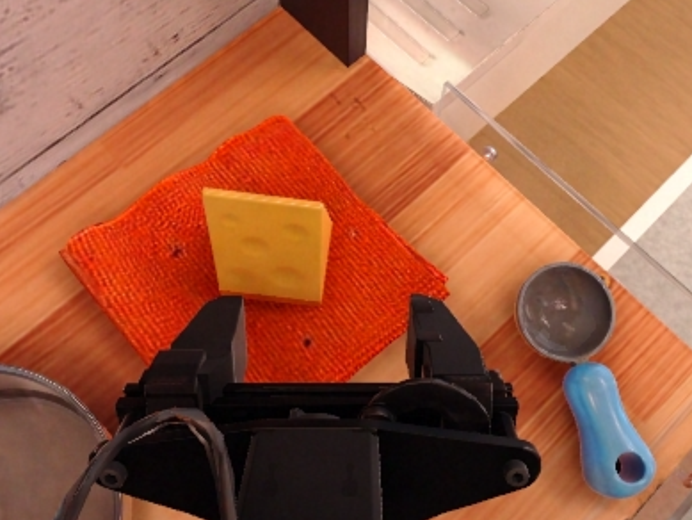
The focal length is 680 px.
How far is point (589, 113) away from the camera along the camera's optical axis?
1.413ft

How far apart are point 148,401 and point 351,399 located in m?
0.049

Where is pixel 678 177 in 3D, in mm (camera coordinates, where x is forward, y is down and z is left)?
(415, -51, -205)

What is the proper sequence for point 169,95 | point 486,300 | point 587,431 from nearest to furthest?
point 587,431 < point 486,300 < point 169,95

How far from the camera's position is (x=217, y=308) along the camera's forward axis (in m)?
0.199

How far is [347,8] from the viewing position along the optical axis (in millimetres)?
262

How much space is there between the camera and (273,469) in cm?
13.7

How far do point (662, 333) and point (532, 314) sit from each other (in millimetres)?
51

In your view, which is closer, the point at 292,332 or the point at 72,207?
the point at 292,332

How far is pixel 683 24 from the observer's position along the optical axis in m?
0.454

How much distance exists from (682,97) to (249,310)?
33.5 centimetres

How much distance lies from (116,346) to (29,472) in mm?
52

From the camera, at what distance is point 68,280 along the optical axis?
10.42 inches

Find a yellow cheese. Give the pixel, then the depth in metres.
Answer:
[260, 251], 0.230 metres

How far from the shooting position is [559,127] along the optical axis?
1.401ft

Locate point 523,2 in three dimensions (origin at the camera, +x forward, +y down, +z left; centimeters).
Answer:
(31.1, -11.8, -8.2)

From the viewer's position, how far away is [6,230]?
27.2 centimetres
